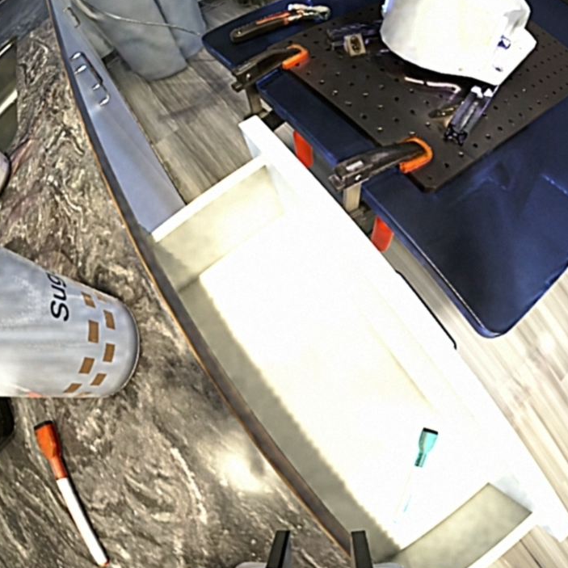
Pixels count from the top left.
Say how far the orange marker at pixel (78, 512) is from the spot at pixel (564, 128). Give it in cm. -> 66.1cm
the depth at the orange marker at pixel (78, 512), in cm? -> 18.9cm
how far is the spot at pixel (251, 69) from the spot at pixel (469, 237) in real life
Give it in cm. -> 30.7cm
